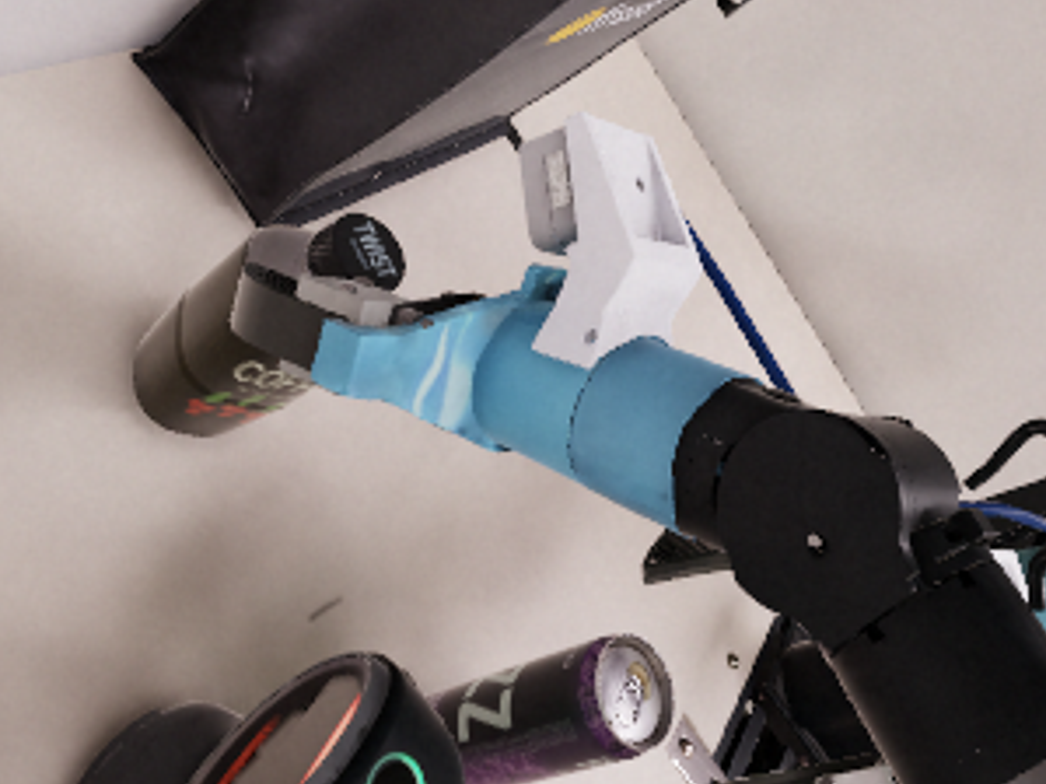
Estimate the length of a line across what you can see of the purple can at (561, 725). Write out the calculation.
Actual span ≈ 5.5 cm
Opposite edges: (539, 658), (577, 773)
Span in pixels = sqrt((577 - 539)^2 + (773 - 658)^2) = 121 px
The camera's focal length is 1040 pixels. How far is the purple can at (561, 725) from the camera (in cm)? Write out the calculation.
Distance from the camera = focal length * actual span / span in pixels = 1040 * 5.5 / 121 = 47.3 cm
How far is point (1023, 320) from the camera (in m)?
1.092
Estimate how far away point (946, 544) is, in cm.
28.2
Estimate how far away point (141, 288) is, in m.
0.545
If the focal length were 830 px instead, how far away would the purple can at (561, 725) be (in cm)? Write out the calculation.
Distance from the camera = focal length * actual span / span in pixels = 830 * 5.5 / 121 = 37.7 cm
